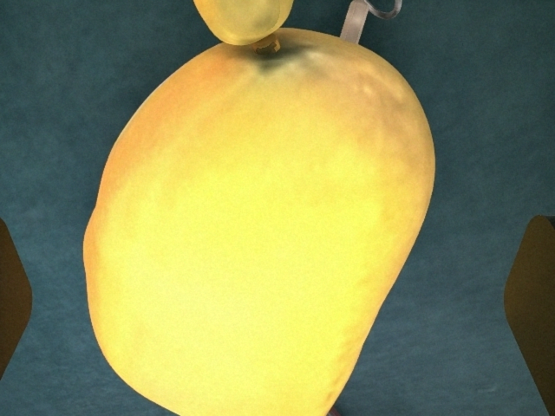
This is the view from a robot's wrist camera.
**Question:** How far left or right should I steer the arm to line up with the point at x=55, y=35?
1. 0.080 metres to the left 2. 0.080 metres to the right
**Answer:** 1

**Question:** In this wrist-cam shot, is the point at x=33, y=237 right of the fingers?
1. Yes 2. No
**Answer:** 2

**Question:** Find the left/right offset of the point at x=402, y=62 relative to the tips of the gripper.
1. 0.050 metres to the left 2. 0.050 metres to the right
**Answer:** 2

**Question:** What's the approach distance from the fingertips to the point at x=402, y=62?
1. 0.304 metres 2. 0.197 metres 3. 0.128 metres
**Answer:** 3

